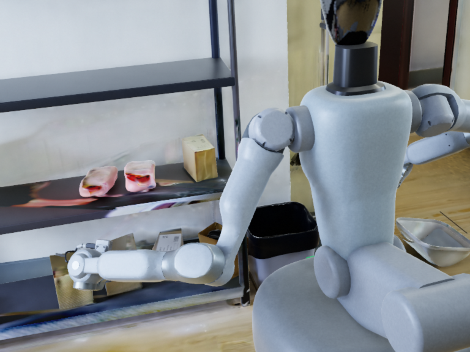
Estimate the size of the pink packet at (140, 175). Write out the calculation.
Actual span ≈ 9.4 cm
Opposite edges: (125, 177), (154, 175)
Span in pixels = √((154 - 125)² + (177 - 175)²) = 29 px
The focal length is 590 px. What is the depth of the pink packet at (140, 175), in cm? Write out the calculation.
Distance = focal length × actual span / span in pixels = 590 × 9.4 / 29 = 191.2 cm
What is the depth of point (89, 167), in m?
2.039
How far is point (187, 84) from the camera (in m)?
1.660
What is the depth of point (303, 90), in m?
2.243
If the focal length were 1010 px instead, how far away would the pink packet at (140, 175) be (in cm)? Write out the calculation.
Distance = focal length × actual span / span in pixels = 1010 × 9.4 / 29 = 327.4 cm
